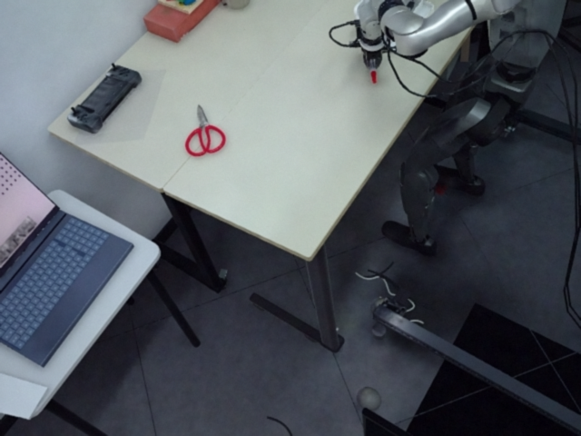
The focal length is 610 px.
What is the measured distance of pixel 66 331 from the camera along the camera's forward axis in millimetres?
1419

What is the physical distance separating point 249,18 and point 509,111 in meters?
0.753

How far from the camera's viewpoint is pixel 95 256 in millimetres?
1521

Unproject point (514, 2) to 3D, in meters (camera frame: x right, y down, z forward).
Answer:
(0.442, -0.426, 1.204)

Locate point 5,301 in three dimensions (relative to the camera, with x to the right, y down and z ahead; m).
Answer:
(-0.692, 0.202, 1.481)

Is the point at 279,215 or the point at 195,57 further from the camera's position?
the point at 195,57

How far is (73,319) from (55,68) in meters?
0.632

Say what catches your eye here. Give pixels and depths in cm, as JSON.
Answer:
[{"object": "wooden stacking toy", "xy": [189, 10], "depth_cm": 167.1}, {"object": "white rectangular slab", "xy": [23, 401], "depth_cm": 134.7}, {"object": "red scissors", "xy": [201, 123], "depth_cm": 151.2}, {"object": "dark grey remote controller", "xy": [125, 82], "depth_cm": 158.6}, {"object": "red box", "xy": [161, 14], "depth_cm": 169.4}]

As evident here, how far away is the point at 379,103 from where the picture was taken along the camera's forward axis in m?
1.487

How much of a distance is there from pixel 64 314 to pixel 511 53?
120.2cm

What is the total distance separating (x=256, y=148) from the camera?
1455 mm

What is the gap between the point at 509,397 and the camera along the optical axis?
71.55 inches

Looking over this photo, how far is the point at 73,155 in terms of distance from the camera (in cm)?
172.1

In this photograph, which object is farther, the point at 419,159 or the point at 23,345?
the point at 419,159

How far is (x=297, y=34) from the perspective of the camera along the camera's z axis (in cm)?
165.6

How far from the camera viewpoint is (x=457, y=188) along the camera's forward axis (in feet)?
7.224

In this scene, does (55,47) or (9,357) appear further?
(55,47)

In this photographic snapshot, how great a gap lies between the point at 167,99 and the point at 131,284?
0.485 m
